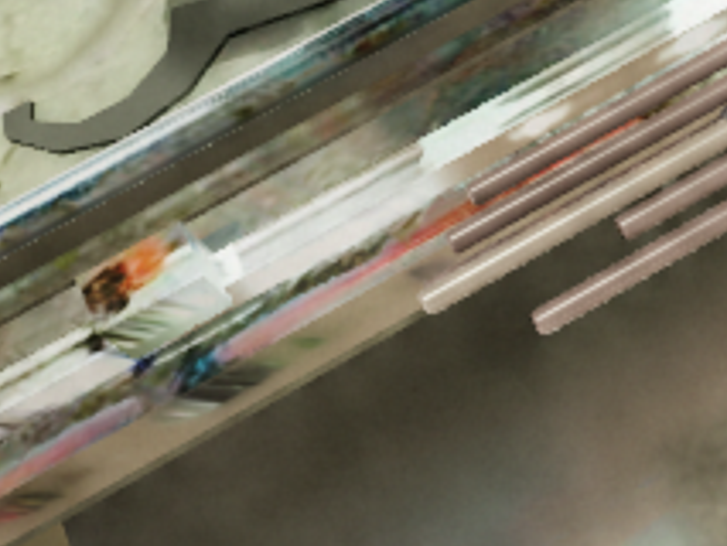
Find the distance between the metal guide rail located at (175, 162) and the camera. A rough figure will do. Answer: Approximately 22 inches
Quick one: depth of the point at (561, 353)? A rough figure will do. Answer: Approximately 48 inches
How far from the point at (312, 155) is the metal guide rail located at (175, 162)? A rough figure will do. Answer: Approximately 3 inches
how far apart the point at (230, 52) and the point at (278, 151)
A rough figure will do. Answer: Approximately 3 inches
